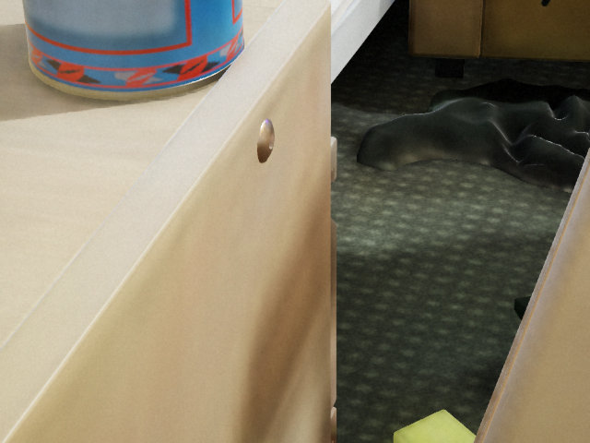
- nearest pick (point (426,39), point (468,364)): point (468,364)
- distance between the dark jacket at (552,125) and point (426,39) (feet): 0.7
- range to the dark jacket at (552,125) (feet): 6.3
